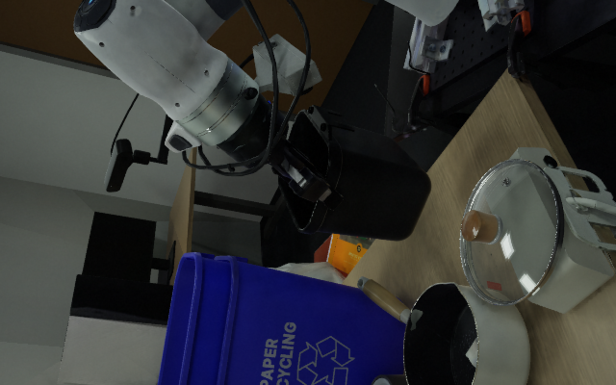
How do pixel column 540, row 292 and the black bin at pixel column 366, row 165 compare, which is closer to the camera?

pixel column 540, row 292

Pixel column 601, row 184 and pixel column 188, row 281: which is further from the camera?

pixel column 188, row 281

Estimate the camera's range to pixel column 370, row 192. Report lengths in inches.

approximately 28.8 in

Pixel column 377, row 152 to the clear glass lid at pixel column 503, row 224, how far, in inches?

approximately 7.8 in

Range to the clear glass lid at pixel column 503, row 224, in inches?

approximately 25.2 in

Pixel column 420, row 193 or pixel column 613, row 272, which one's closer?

pixel column 613, row 272

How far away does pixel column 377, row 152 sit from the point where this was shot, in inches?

approximately 30.2 in

